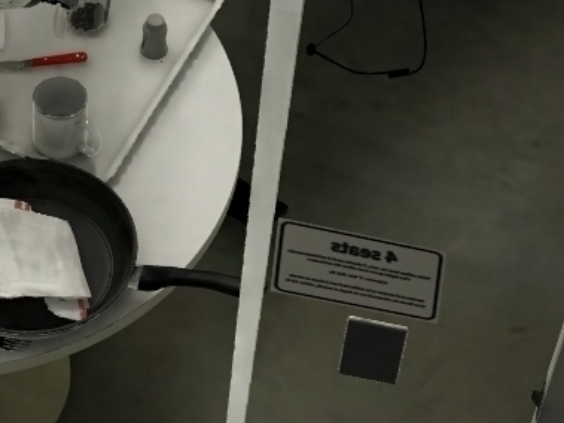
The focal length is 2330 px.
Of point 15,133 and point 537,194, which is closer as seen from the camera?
point 15,133

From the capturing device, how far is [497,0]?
15.565 ft

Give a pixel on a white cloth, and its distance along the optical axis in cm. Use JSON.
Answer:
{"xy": [33, 243], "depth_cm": 330.1}

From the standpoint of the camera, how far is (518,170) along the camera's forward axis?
4484mm

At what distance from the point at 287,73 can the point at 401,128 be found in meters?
2.121

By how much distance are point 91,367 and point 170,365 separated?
14.1 cm

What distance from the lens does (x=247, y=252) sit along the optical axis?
2.671 metres

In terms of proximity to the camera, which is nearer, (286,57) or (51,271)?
(286,57)

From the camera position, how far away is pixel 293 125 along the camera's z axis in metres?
4.504

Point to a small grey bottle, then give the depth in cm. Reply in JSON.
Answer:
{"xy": [155, 39], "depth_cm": 358.3}

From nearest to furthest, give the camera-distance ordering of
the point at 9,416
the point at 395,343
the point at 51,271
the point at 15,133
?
the point at 395,343 < the point at 51,271 < the point at 15,133 < the point at 9,416

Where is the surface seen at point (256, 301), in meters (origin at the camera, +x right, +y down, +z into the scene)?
(-0.030, 0.106, 2.743)

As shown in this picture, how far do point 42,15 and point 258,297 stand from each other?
1063 millimetres

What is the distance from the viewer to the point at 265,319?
4.228 metres

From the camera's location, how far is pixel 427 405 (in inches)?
163.20

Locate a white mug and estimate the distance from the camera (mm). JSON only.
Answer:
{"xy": [60, 125], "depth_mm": 3422}

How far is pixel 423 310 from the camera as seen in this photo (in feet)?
8.884

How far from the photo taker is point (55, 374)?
13.455ft

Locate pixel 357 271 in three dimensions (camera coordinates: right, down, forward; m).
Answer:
(0.087, 0.069, 2.673)

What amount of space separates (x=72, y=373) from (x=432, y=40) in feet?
3.499
